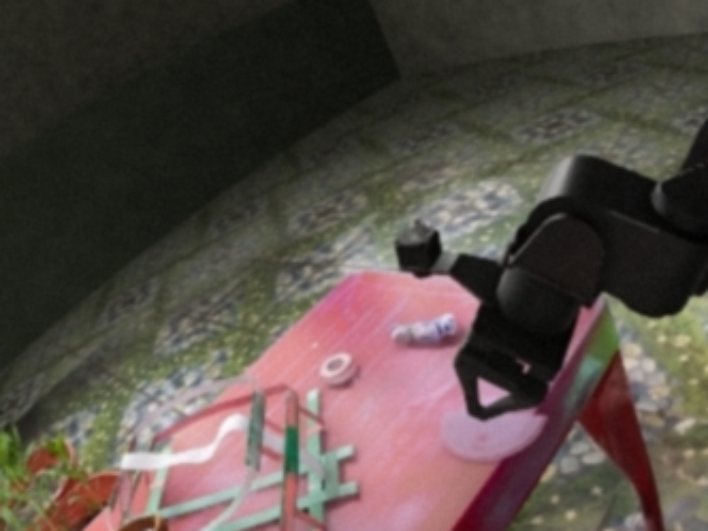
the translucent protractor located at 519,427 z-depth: 51cm
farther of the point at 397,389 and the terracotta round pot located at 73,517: the terracotta round pot located at 73,517
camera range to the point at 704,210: 30cm
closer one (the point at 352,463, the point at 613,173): the point at 613,173
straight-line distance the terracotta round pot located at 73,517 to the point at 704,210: 131cm
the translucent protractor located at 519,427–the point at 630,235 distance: 26cm
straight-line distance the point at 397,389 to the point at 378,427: 6cm
